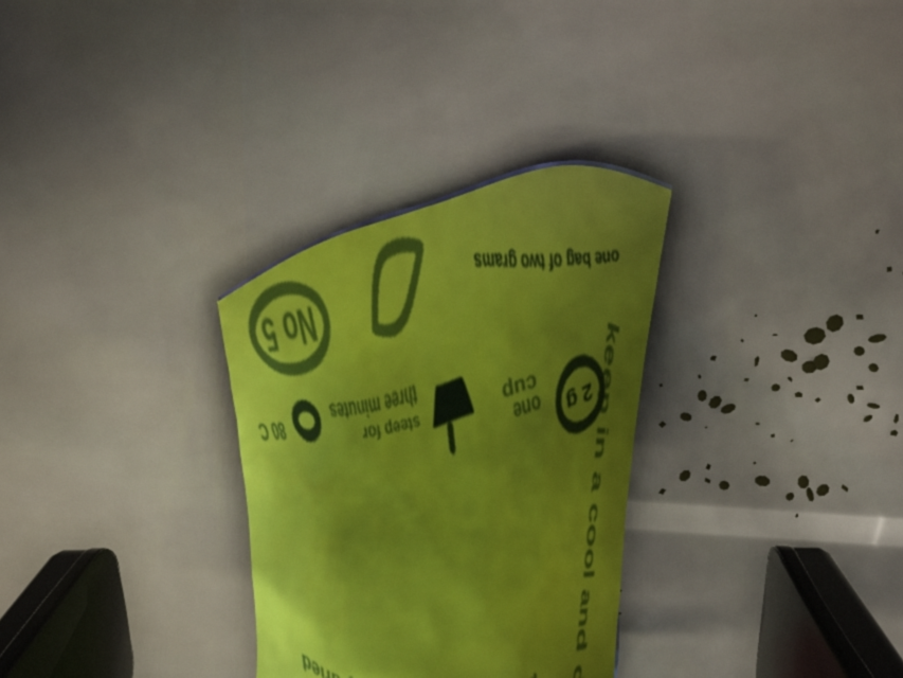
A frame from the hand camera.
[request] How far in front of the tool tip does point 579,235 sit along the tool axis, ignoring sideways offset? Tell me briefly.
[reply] 7 mm along the approach axis.
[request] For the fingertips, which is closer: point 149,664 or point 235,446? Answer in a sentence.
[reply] Point 235,446 sits closer.
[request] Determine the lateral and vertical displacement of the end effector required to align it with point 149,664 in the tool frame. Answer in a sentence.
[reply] Go 52 mm left and 32 mm down.
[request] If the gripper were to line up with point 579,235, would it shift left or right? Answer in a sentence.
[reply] Pretty sure it's right.
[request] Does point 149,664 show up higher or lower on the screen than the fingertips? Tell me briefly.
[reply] Point 149,664 is lower in the camera image.
